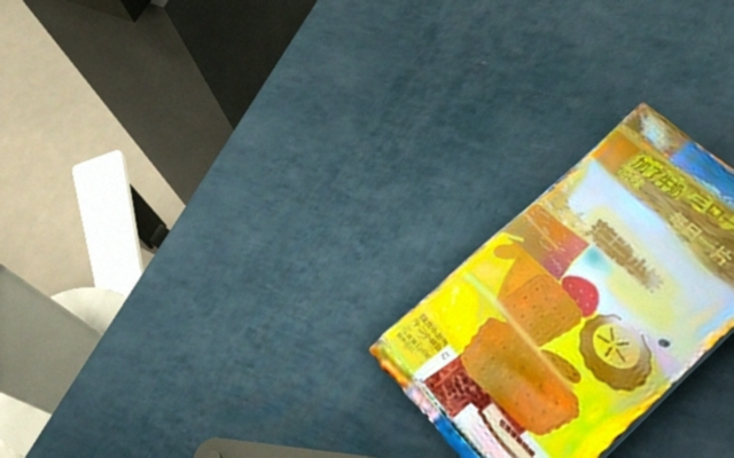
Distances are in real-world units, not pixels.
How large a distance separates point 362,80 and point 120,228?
686mm

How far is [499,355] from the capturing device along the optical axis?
0.946ft

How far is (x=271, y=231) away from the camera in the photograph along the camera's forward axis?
36.0 cm

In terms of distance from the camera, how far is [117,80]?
56.8cm

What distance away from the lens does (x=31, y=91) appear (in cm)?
139.5

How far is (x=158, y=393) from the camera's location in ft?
1.10

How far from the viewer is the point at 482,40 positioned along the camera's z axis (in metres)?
0.39

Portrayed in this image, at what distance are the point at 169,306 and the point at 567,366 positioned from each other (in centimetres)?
17.5

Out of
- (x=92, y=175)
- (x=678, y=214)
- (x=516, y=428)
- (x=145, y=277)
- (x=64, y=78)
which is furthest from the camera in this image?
(x=64, y=78)

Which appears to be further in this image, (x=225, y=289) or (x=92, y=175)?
(x=92, y=175)

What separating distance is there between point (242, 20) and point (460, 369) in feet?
1.02

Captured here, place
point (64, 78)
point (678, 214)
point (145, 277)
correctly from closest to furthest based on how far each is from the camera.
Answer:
point (678, 214)
point (145, 277)
point (64, 78)

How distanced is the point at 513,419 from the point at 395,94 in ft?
0.57

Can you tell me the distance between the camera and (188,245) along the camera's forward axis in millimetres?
364

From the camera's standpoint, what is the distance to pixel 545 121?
36.2 cm

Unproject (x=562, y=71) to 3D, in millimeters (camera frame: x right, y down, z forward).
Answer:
(92, -75, 372)

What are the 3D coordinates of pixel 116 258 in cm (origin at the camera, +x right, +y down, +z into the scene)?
(-31.2, 3.6, 97.9)

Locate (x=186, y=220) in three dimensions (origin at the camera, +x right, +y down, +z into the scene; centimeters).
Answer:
(-8.5, -0.4, 37.0)

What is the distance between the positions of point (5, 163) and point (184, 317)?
1.13 metres

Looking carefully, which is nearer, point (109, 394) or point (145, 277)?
point (109, 394)

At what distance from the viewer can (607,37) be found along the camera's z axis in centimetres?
37.6

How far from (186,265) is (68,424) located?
0.08 m

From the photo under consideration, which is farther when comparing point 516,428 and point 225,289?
point 225,289
